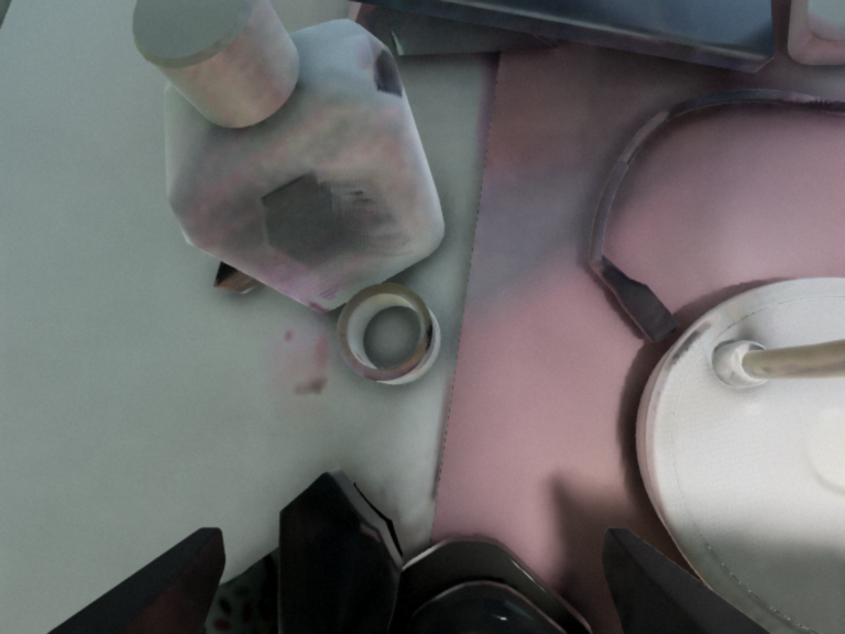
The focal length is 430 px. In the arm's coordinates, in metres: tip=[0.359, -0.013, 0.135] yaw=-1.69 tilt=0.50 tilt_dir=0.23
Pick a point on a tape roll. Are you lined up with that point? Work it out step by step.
Tape roll: pixel (393, 327)
Spot straight below the gripper: (446, 498)
Gap right in the picture ≈ -0.020 m
Gap up in the picture ≈ 0.061 m
Picture right, in the arm's axes = (cos(yaw), sin(yaw)) = (cos(-1.69), sin(-1.69)) = (-0.119, -0.993)
Picture up, in the arm's axes = (-sin(yaw), cos(yaw)) = (0.993, -0.119)
Move = gap right × picture right + gap up × picture up = -0.020 × (-0.119, -0.993) + 0.061 × (0.993, -0.119) = (0.063, 0.013) m
Target = tip + move = (0.359, -0.013) + (0.063, 0.013) = (0.422, 0.000) m
Distance to move = √(0.063² + 0.013²) = 0.064 m
Lined up (within 0.02 m)? 0.064 ≥ 0.02, so no
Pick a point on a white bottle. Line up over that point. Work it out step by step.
White bottle: pixel (319, 157)
Spot straight below the gripper: (446, 498)
Gap right in the picture ≈ -0.017 m
Gap up in the picture ≈ 0.085 m
Picture right, in the arm's axes = (cos(yaw), sin(yaw)) = (cos(-1.69), sin(-1.69)) = (-0.119, -0.993)
Picture up, in the arm's axes = (-sin(yaw), cos(yaw)) = (0.993, -0.119)
Move = gap right × picture right + gap up × picture up = -0.017 × (-0.119, -0.993) + 0.085 × (0.993, -0.119) = (0.086, 0.007) m
Target = tip + move = (0.359, -0.013) + (0.086, 0.007) = (0.445, -0.006) m
Distance to move = √(0.086² + 0.007²) = 0.086 m
Lined up before the move (within 0.02 m)? 0.086 ≥ 0.02, so no
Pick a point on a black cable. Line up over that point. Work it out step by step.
Black cable: pixel (659, 316)
Spot straight below the gripper: (446, 498)
Gap right in the picture ≈ 0.070 m
Gap up in the picture ≈ 0.059 m
Picture right, in the arm's axes = (cos(yaw), sin(yaw)) = (cos(-1.69), sin(-1.69)) = (-0.119, -0.993)
Picture up, in the arm's axes = (-sin(yaw), cos(yaw)) = (0.993, -0.119)
Move = gap right × picture right + gap up × picture up = 0.070 × (-0.119, -0.993) + 0.059 × (0.993, -0.119) = (0.050, -0.077) m
Target = tip + move = (0.359, -0.013) + (0.050, -0.077) = (0.409, -0.090) m
Distance to move = √(0.050² + (-0.077)²) = 0.092 m
Lined up before the move (within 0.02 m)? 0.092 ≥ 0.02, so no
